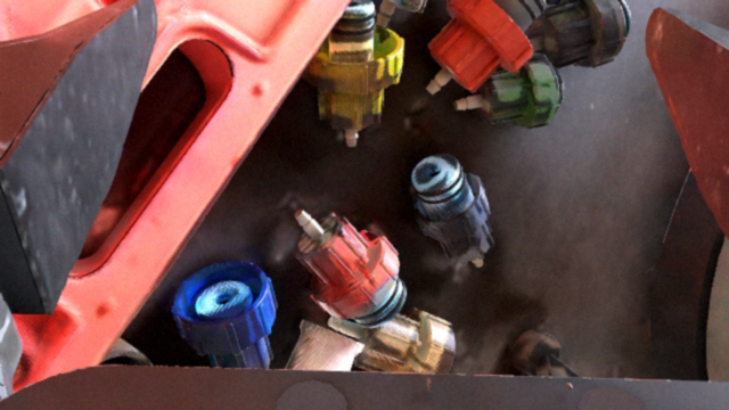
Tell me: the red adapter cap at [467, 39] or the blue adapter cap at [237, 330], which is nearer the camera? The blue adapter cap.
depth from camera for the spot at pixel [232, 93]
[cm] Approximately 35.2 cm.
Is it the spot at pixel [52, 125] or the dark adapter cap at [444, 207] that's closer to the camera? The spot at pixel [52, 125].
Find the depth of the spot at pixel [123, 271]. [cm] Approximately 33.6 cm.
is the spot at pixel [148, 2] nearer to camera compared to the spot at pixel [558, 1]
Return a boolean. True
